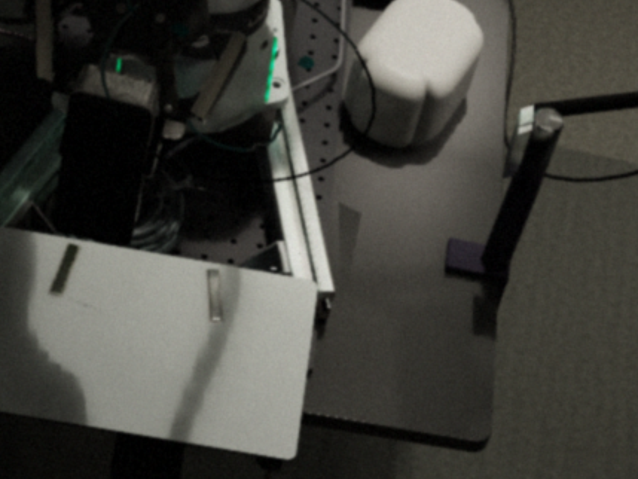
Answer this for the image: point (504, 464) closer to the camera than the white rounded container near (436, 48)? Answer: no
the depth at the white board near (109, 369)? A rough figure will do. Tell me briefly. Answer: I'd say 1.9 m.
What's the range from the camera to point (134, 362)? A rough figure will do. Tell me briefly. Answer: 1.9 m.
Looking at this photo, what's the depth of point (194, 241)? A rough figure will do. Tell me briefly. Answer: 2.0 m, roughly.
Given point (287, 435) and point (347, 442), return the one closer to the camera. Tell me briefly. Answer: I'd say point (287, 435).
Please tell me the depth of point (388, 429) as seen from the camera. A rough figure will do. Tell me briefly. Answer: 1.9 m, roughly.
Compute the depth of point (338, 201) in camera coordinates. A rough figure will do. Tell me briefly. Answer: The depth is 2.1 m.
